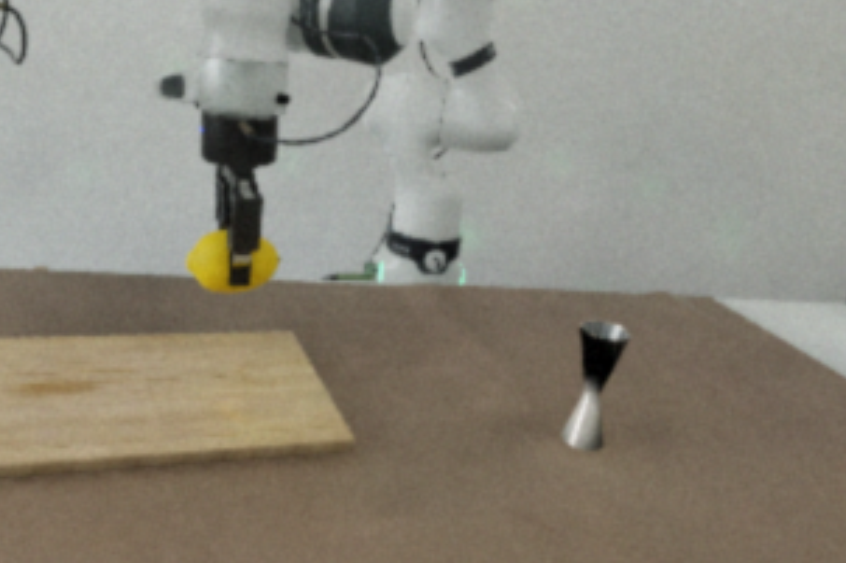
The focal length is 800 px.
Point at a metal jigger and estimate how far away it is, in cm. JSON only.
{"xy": [595, 348], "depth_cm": 73.5}
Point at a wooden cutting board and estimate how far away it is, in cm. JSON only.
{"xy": [43, 393], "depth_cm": 71.9}
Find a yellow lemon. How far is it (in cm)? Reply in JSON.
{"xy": [211, 264], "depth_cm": 80.1}
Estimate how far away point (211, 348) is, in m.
0.849
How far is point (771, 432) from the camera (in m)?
0.839
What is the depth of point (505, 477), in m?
0.698
